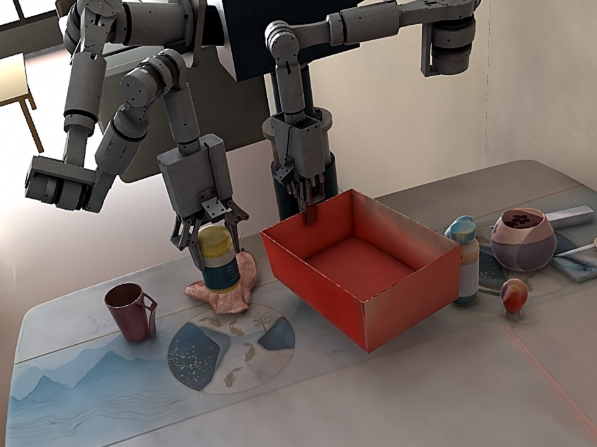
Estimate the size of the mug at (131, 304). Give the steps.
Real span: about 12.5 cm
Endpoints: (120, 284), (150, 339)
Span in the image = sqrt((150 - 120)^2 + (339 - 284)^2) = 63 px
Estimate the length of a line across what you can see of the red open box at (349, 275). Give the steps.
Real span: about 23.2 cm
Endpoints: (318, 313), (401, 213)
Span in the image = sqrt((401 - 318)^2 + (313 - 213)^2) = 130 px
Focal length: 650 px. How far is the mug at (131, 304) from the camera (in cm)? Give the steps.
Depth = focal length * real span / span in the image = 650 * 12.5 / 63 = 129.0 cm
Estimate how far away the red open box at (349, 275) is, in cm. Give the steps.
Depth = focal length * real span / span in the image = 650 * 23.2 / 130 = 116.0 cm
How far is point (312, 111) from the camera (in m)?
1.468
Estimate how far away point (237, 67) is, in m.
1.327
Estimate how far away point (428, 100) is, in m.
1.899
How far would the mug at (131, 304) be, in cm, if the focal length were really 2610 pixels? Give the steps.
Depth = focal length * real span / span in the image = 2610 * 12.5 / 63 = 517.9 cm
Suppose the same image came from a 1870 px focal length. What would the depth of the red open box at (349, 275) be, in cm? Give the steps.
Depth = focal length * real span / span in the image = 1870 * 23.2 / 130 = 333.7 cm
